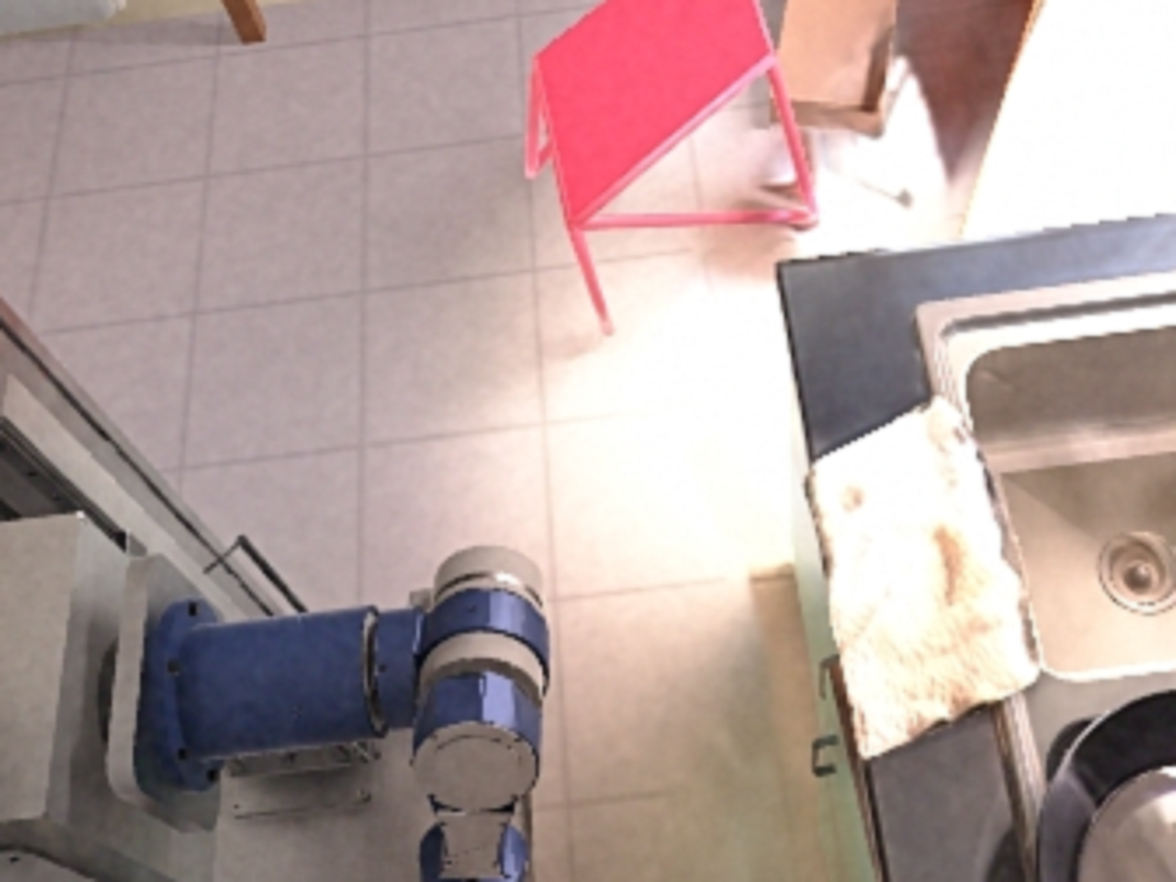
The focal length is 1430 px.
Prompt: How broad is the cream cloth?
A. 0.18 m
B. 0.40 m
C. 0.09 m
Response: A

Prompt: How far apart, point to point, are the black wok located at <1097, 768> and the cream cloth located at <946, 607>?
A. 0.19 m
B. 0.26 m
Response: A

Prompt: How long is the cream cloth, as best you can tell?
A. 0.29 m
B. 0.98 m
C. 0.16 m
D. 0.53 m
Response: A

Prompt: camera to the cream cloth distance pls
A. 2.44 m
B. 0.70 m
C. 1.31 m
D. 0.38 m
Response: C

